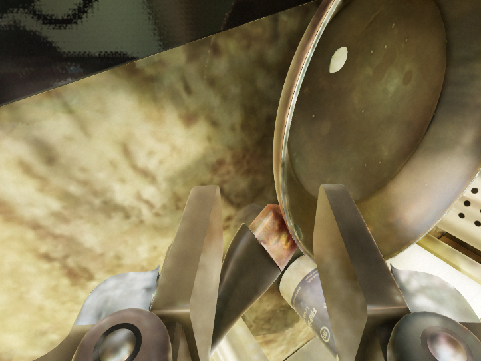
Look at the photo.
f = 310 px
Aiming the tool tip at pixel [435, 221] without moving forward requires 13.5 cm to the right and 9.5 cm down.
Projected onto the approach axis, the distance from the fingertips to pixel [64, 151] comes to 4.7 cm.
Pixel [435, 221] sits 24.1 cm from the camera.
